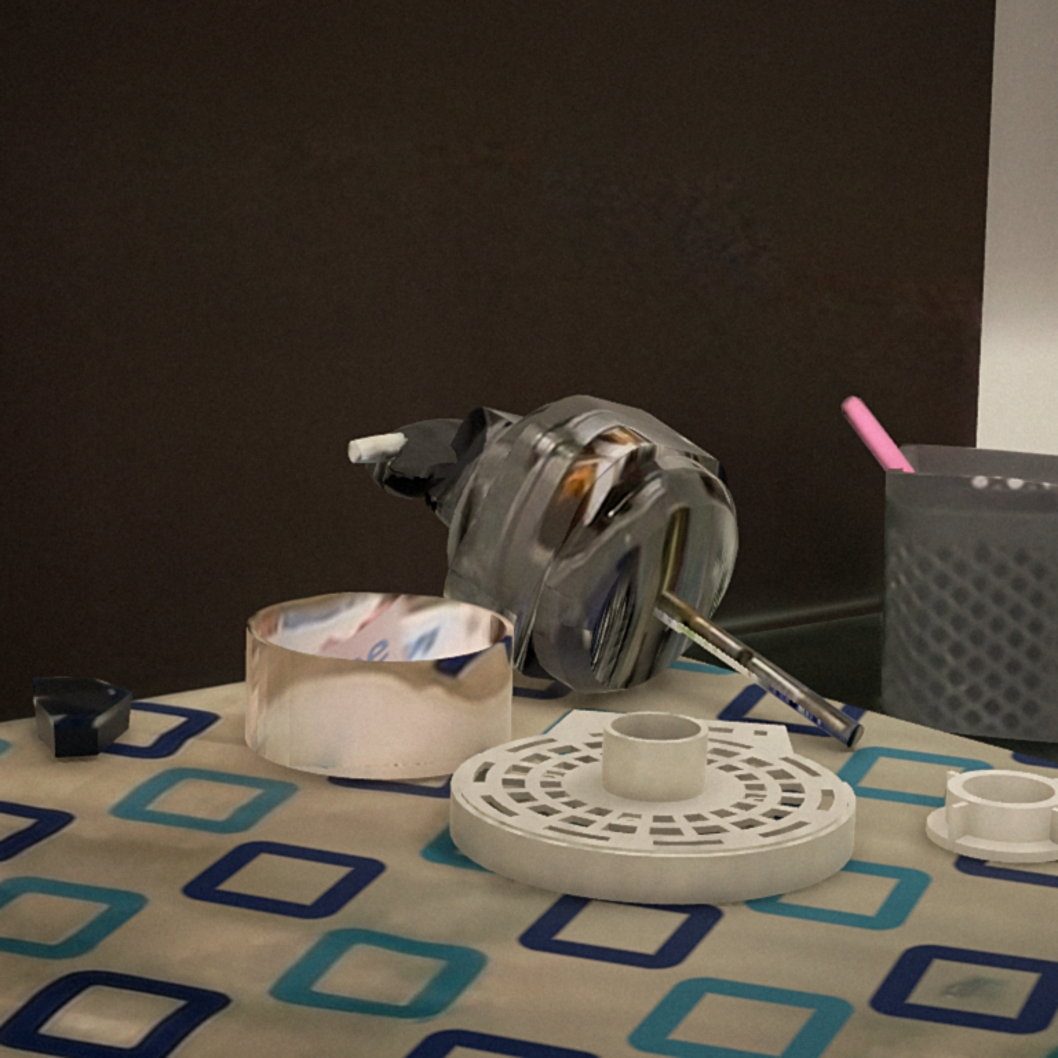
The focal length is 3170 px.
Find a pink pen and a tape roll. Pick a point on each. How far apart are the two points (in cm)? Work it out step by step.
Pink pen: at (857, 420), depth ~ 141.8 cm
Tape roll: at (411, 711), depth ~ 91.7 cm
Offset in the image plane ~ 20.7 cm
Depth offset = 141.8 - 91.7 = 50.1 cm
Distance = sqrt(offset in the image plane**2 + depth offset**2) = sqrt(20.7**2 + 50.1**2) = 54.2 cm
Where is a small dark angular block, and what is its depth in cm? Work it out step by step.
Position in the image: (72, 704)
Edge pixels: (35, 717), (129, 717)
Apparent size = 129 - 35 = 94 px
Physical size ~ 2.8 cm
Depth = focal length * physical size / apparent size = 3170 * 2.8 / 94 = 94.4 cm
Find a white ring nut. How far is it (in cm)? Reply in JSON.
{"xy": [976, 803], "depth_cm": 87.2}
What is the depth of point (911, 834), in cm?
89.0
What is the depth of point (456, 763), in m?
0.928
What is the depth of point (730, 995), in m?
0.768
